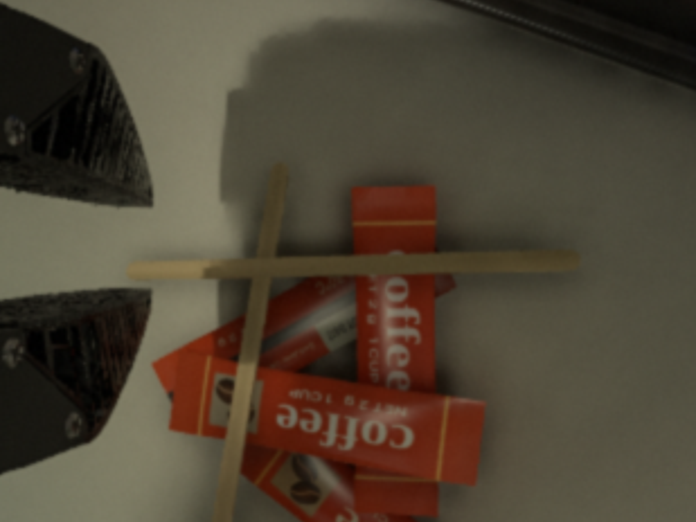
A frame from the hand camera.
Find the distance between the coffee sachet located at x=327, y=428 and the camera. A rough figure will do.
around 22 cm

Estimate depth: the stirrer located at x=336, y=264. A rough figure will do.
around 23 cm

Report the depth value at the spot at x=591, y=345. A rough figure will do.
around 22 cm

How much distance separates the camera from the spot at x=395, y=417? A rough figure will do.
around 22 cm

